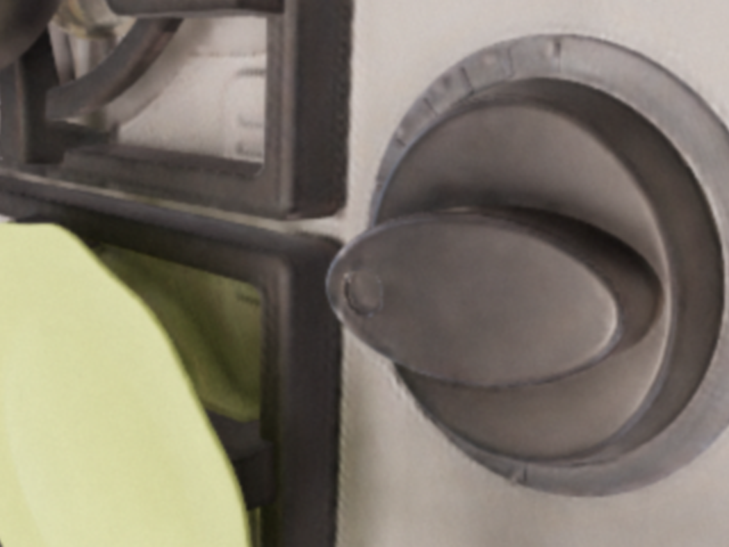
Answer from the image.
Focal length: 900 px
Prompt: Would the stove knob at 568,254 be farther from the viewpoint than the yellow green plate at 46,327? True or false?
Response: false

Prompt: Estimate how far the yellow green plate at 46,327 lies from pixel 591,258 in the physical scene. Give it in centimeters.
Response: 10.2 centimeters

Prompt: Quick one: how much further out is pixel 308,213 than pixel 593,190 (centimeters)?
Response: 3.7 centimeters

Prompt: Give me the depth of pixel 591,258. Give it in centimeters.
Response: 8.6 centimeters

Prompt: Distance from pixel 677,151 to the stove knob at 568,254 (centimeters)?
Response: 2.1 centimeters

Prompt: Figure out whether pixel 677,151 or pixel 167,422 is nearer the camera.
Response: pixel 677,151

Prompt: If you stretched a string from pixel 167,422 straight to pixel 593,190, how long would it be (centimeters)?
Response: 7.2 centimeters

